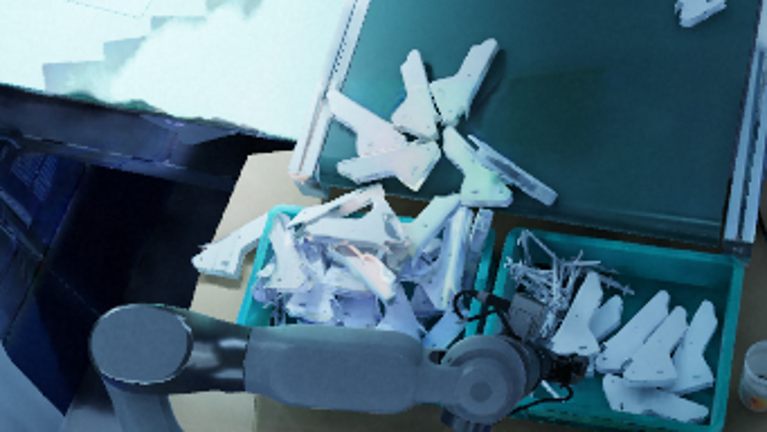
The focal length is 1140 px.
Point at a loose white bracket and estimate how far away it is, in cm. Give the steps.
Pixel: (403, 158)
Endpoints: (357, 182), (438, 158)
Size in the image = √((438 - 357)² + (182 - 158)²) = 84 px
Physical size ≈ 12.7 cm
Depth = focal length × physical size / size in the image = 1140 × 12.7 / 84 = 172.4 cm
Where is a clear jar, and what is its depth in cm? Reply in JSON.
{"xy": [756, 392], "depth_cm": 150.8}
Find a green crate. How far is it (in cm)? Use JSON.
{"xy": [653, 266], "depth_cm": 164.4}
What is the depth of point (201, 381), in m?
1.167
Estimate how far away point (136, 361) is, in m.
1.138
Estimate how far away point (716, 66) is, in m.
1.690
